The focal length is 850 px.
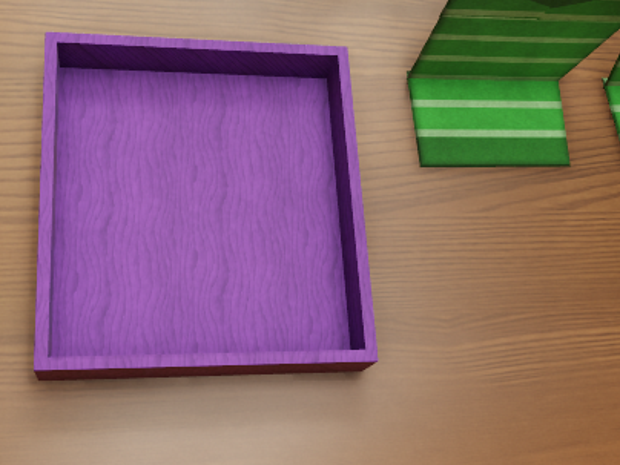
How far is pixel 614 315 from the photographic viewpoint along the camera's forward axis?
0.653m

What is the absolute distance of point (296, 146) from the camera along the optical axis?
635mm

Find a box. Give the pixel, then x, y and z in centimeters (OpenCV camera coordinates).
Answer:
(175, 204), at (-9.5, -2.0, 59.9)

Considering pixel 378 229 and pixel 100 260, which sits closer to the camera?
pixel 100 260

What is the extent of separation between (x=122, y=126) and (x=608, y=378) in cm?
40.1

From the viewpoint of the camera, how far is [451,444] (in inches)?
23.30

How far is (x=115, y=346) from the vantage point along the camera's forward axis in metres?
0.557

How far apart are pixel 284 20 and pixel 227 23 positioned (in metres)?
0.046

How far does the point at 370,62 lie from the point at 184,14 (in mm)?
151

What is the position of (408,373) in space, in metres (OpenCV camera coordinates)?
(0.069, 0.099, 0.601)

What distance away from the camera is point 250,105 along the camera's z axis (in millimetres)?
638

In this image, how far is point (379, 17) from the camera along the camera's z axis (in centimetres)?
69.5

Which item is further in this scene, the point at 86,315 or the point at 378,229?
the point at 378,229

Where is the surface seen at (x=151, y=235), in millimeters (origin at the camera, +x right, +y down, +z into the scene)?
(-110, 2, 587)

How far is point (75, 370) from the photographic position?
1.693ft

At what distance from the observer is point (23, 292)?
56.0 centimetres

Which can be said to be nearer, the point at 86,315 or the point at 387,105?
the point at 86,315

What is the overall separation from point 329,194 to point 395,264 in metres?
0.071
